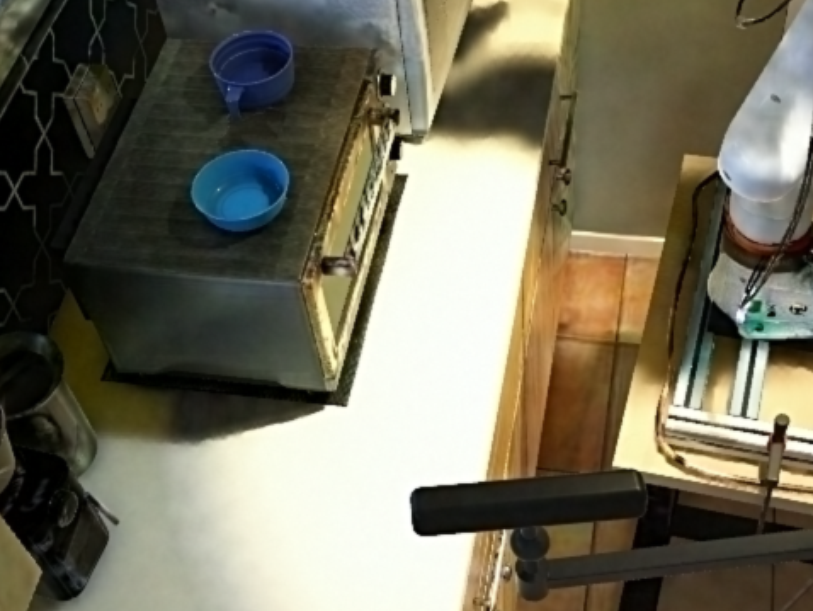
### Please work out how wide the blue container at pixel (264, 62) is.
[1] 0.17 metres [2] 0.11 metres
2

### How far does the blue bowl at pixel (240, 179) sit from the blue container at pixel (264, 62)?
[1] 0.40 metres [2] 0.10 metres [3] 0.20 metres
3

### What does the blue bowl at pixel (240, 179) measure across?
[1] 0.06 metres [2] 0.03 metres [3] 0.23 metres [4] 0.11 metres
4

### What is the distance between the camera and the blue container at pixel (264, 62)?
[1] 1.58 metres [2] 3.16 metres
1

